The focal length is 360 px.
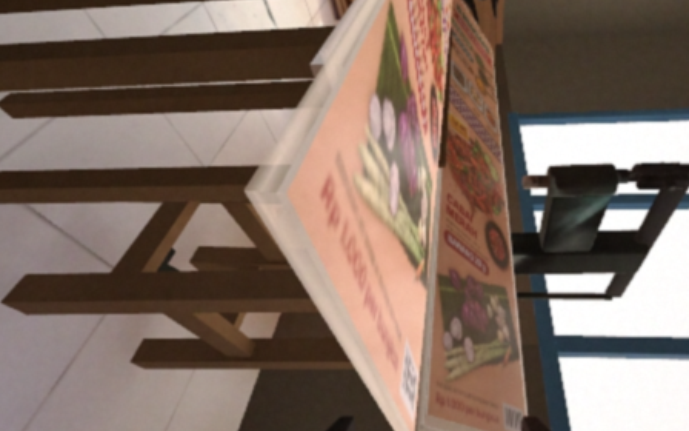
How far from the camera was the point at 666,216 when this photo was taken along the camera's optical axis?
0.39m

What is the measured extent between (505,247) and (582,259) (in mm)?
254

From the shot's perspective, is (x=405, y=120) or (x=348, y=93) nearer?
(x=348, y=93)

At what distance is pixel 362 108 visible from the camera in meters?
0.07

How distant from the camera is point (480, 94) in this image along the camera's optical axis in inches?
16.90

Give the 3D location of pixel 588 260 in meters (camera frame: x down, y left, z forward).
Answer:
(0.070, -0.375, 0.485)

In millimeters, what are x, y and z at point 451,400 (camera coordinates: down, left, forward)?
(105, -67, 216)

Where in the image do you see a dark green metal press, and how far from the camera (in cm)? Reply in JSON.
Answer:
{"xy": [579, 250], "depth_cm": 47.5}

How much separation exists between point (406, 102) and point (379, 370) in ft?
0.27

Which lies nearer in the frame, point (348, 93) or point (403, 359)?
point (348, 93)

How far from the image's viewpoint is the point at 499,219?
1.134ft

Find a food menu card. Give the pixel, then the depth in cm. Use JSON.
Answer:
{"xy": [348, 163], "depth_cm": 6.8}

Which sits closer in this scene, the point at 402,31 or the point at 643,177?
the point at 402,31

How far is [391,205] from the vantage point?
10.0 centimetres

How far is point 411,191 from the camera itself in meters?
0.13

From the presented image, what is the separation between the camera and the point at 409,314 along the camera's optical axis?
0.13m

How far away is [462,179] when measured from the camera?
31.3 cm

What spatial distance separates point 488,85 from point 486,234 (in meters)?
0.27

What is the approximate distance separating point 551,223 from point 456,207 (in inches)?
9.63
